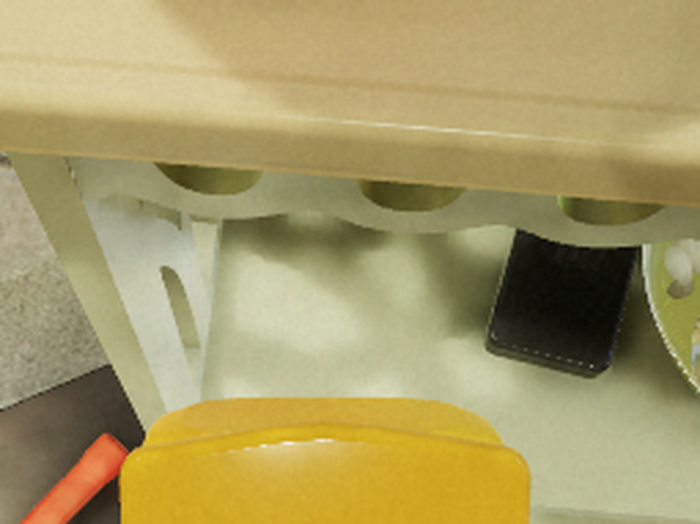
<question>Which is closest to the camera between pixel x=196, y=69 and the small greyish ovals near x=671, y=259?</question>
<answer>Pixel x=196, y=69</answer>
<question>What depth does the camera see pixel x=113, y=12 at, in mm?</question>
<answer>170 millimetres</answer>
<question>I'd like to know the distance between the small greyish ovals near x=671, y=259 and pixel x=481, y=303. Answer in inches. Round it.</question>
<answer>3 inches</answer>
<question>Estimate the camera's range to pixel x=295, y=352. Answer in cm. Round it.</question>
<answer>51 centimetres</answer>
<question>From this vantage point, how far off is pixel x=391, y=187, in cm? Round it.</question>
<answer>24 centimetres</answer>
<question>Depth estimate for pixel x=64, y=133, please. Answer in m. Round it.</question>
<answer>0.17 metres</answer>
